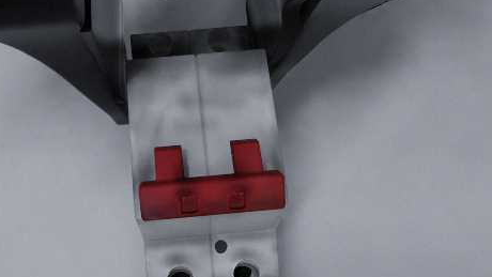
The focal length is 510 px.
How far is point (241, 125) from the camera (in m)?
0.118
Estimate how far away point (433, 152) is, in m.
0.185
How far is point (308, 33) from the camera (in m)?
0.112
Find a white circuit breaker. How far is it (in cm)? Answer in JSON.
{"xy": [215, 255], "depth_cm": 13.1}
